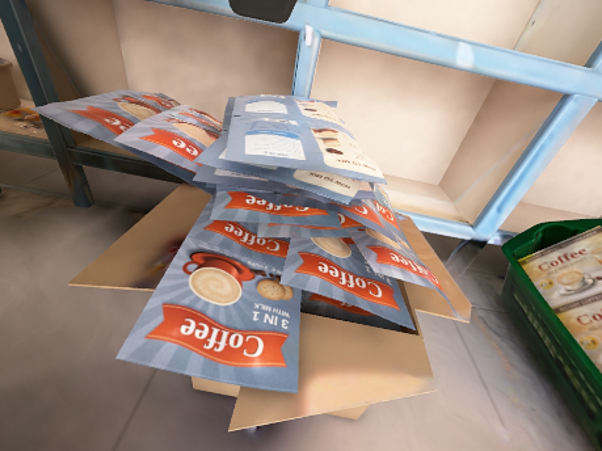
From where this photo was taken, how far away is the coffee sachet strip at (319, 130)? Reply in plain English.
The coffee sachet strip at (319, 130) appears at a camera distance of 24.2 centimetres.
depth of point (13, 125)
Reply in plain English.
Point (13, 125) lies at roughly 67.8 centimetres from the camera.
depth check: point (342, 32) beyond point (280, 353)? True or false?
true
